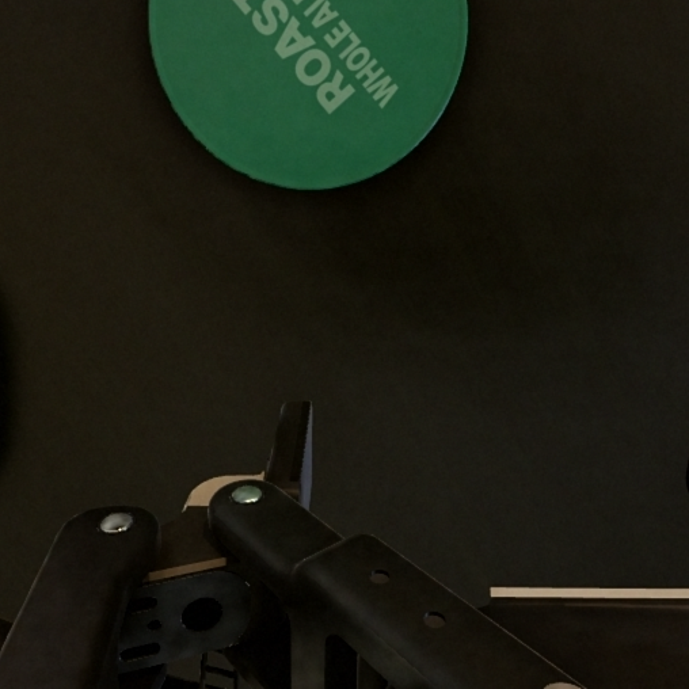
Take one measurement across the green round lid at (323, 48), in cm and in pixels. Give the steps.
Actual size ≈ 8.8 cm
Opposite edges: (150, 48), (464, 48)
Size in the image = 464 − 150 = 314 px
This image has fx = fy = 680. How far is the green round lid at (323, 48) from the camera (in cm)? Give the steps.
Depth = focal length × actual size ÷ size in the image = 680 × 8.8 ÷ 314 = 19.1 cm
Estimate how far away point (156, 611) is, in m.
0.097
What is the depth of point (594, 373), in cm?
21.9
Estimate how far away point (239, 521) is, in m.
0.098
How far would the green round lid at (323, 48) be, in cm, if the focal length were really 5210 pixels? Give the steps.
Depth = focal length × actual size ÷ size in the image = 5210 × 8.8 ÷ 314 = 146.0 cm
